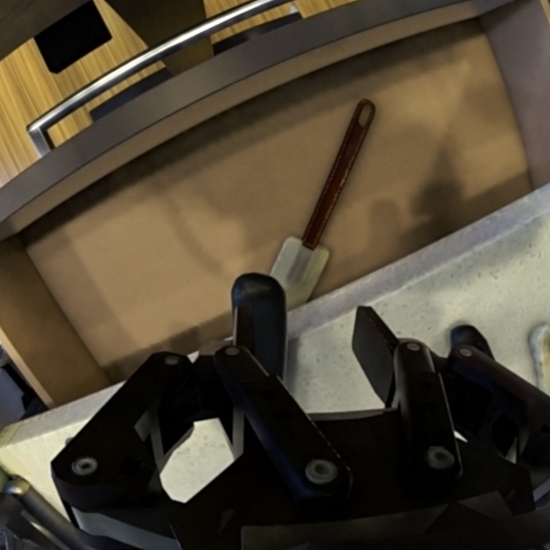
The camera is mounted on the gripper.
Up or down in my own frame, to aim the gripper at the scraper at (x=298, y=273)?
Down.

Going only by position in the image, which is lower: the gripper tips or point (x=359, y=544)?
Point (x=359, y=544).

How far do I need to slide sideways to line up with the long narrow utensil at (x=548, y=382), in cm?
22.5 cm to the right.

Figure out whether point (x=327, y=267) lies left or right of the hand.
Right.

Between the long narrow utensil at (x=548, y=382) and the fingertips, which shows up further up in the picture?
The fingertips.

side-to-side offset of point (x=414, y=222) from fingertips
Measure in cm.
16.9 cm to the right.

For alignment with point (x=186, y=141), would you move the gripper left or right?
Left.

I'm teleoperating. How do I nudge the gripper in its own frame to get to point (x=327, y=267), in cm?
7.0 cm to the right, 5.0 cm down and 24.3 cm forward.

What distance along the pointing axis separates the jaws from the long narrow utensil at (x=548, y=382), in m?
Approximately 0.043 m.

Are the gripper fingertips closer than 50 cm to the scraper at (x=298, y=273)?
Yes.

